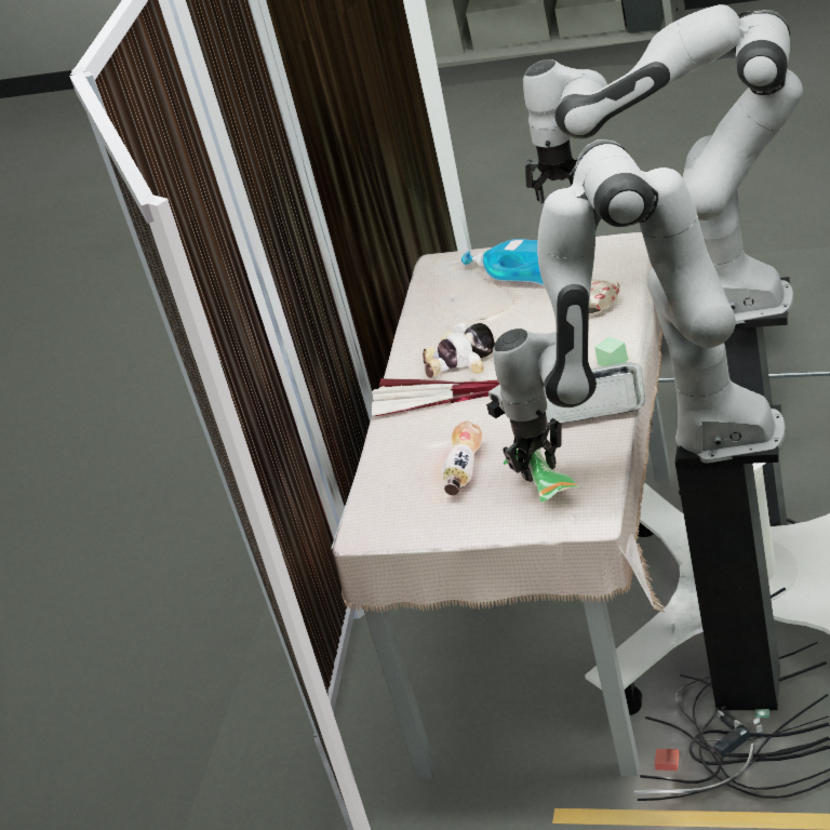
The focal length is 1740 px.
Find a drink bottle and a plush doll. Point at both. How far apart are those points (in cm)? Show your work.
Drink bottle: at (464, 437), depth ~ 373.1 cm
Plush doll: at (452, 355), depth ~ 402.8 cm
Difference in the image plane ~ 18.8 cm
Depth difference = 402.8 - 373.1 = 29.7 cm
Distance = sqrt(difference in the image plane**2 + depth difference**2) = sqrt(18.8**2 + 29.7**2) = 35.2 cm
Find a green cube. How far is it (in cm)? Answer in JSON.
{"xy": [611, 347], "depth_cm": 390.3}
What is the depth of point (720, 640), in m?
3.876
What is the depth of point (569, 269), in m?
3.286
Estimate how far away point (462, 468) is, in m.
3.650
